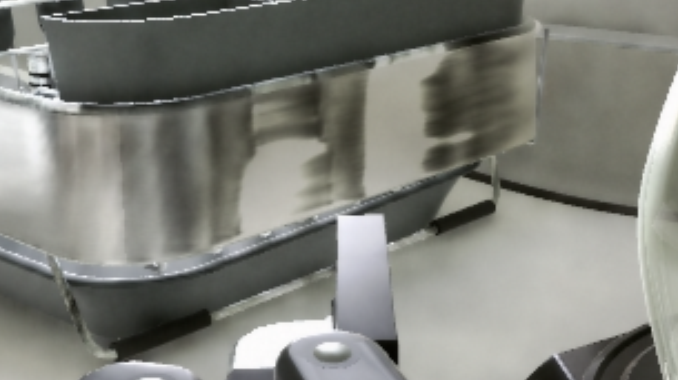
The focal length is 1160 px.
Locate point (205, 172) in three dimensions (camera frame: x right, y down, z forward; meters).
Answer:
(-0.055, -0.007, 0.480)

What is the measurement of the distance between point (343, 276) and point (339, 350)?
0.080 ft

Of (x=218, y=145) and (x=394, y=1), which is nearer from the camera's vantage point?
(x=218, y=145)

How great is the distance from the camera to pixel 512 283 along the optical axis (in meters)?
0.595

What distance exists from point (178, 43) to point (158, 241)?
0.267 ft

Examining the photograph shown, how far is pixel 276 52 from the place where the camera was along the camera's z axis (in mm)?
504

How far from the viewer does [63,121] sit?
0.467 m

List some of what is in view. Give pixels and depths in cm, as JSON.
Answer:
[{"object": "dish rack", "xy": [223, 90], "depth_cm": 48.8}]

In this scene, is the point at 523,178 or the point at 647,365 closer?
the point at 647,365

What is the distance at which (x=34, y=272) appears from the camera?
51.9cm

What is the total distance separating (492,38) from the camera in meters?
0.604

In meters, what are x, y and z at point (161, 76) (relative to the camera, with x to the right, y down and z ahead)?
(-0.072, -0.046, 0.466)

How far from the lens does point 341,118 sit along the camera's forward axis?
533 mm

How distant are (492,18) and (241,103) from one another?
183 mm

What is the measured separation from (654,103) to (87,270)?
346mm

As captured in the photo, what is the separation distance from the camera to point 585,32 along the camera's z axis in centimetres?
73.3

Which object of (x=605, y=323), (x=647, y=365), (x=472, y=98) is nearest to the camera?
(x=647, y=365)

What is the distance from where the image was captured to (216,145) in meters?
0.482
